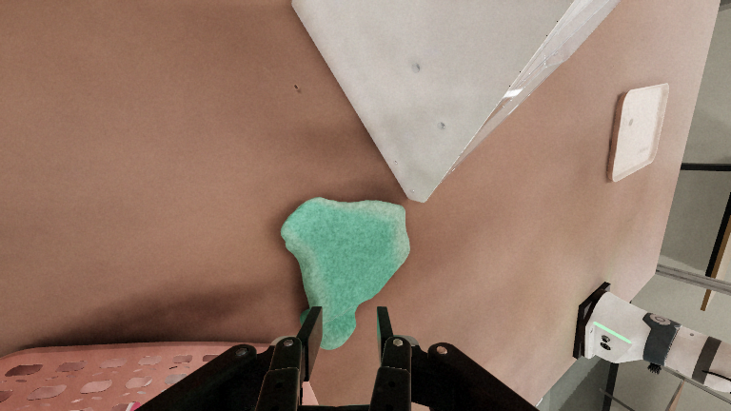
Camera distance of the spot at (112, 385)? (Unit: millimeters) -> ~154 millimeters
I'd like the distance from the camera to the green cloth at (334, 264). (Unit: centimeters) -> ~24.2 centimeters
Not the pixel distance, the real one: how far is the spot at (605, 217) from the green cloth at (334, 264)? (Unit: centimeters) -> ~81.8 centimeters
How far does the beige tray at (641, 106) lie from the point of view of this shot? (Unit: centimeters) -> ~59.7 centimeters
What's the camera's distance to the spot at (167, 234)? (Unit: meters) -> ~0.194 meters
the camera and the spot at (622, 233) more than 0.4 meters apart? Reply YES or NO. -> YES
